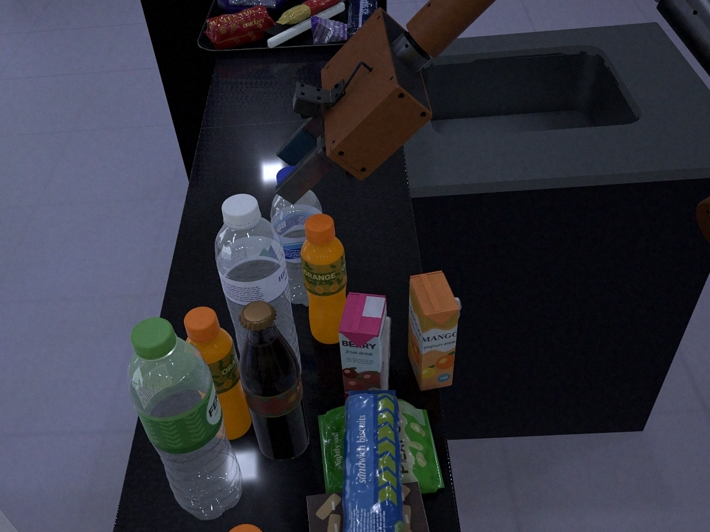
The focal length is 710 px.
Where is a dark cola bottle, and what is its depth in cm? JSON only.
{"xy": [272, 428], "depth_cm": 64.6}
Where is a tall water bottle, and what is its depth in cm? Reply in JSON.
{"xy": [195, 411], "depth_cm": 53.7}
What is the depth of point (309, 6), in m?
1.310
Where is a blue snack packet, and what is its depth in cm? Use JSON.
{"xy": [367, 446], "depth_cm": 61.3}
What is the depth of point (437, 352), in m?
0.693
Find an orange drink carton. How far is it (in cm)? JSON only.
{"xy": [430, 360], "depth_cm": 70.0}
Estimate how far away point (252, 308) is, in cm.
57.6
